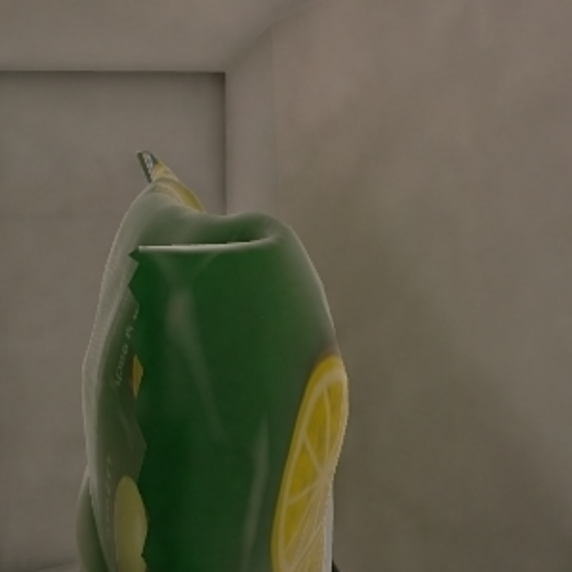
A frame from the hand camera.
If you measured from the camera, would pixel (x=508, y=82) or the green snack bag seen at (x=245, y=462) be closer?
green snack bag seen at (x=245, y=462)
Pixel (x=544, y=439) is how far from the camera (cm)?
8.9
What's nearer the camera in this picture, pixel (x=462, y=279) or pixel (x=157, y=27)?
pixel (x=462, y=279)
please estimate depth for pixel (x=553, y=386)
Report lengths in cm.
8.5
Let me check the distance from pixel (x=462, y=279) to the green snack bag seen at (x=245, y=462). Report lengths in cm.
7.7
